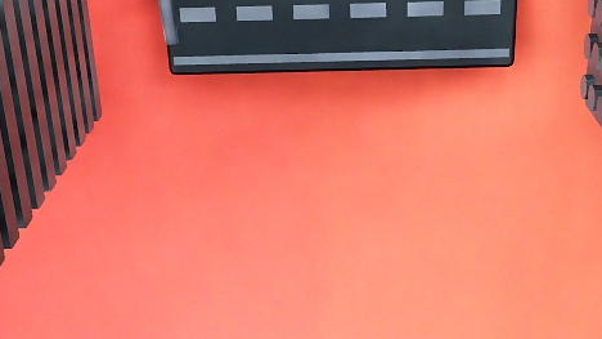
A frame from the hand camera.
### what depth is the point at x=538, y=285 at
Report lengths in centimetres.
Around 15.3 cm.

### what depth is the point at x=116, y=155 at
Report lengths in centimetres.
Around 14.7 cm.

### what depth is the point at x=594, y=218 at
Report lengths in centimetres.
Around 14.8 cm.

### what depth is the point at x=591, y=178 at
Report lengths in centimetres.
Around 14.6 cm.

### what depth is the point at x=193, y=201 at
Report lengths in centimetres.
Around 15.0 cm.

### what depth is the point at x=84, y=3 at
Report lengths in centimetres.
Around 11.4 cm.

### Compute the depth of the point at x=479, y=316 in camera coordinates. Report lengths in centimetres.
The depth is 15.6 cm.

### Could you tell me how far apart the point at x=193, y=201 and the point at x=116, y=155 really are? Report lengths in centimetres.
Roughly 1.4 cm.

